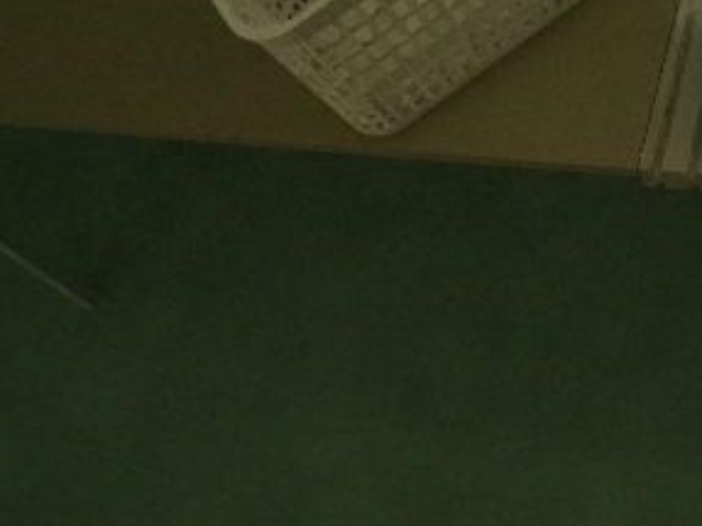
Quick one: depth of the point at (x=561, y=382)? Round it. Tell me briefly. Estimated at 1.8 m.
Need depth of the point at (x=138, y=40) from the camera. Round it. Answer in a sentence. I'd say 1.3 m.
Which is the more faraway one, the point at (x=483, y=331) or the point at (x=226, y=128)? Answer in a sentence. The point at (x=483, y=331) sits farther back.
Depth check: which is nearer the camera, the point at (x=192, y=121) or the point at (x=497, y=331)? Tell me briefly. Closer: the point at (x=192, y=121)
